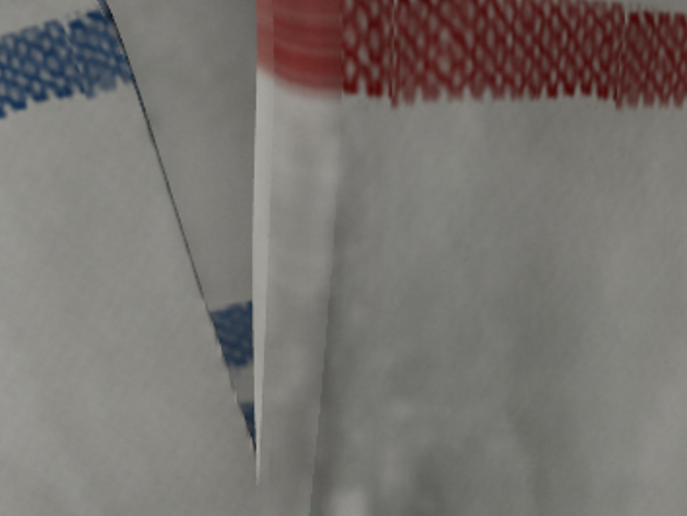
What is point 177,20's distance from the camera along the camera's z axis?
15.8cm

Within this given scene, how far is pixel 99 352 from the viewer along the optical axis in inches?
6.65

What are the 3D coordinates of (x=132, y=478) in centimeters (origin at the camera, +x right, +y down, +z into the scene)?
(-3.0, 3.2, 17.3)

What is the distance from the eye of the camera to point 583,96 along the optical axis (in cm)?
13.4

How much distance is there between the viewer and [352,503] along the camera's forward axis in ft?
0.40

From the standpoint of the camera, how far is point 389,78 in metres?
0.12

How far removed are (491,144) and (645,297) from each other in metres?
0.04

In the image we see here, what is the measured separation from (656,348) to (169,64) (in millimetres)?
72

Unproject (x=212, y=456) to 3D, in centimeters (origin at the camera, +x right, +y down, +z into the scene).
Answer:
(-1.9, 2.8, 17.3)

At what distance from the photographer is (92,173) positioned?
0.16 metres

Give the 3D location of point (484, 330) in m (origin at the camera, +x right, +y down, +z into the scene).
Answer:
(0.015, 0.008, 0.132)

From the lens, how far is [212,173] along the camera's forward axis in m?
0.17

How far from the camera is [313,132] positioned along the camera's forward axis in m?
0.11

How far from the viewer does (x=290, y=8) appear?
0.11m
